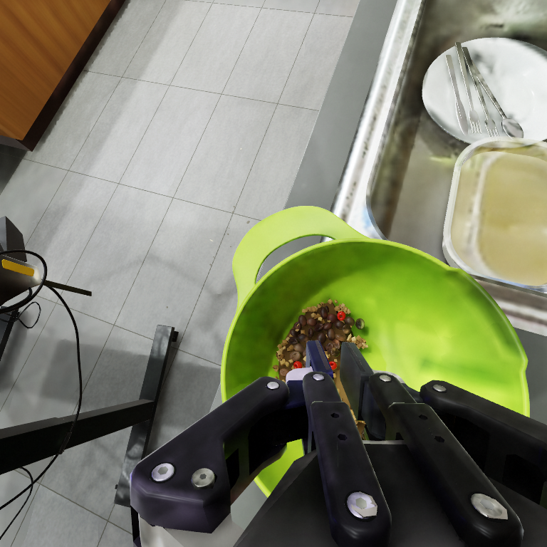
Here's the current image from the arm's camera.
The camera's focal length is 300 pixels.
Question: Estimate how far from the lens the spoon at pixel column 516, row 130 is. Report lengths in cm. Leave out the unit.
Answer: 43.6

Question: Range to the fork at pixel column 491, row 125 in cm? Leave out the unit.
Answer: 44.5

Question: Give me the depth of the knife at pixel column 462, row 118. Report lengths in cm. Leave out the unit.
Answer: 45.4

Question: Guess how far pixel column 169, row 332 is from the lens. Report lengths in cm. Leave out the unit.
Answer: 111.9

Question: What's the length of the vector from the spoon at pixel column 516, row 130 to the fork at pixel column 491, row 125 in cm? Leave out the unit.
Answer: 3.2

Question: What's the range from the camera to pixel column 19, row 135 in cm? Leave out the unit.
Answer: 145.0

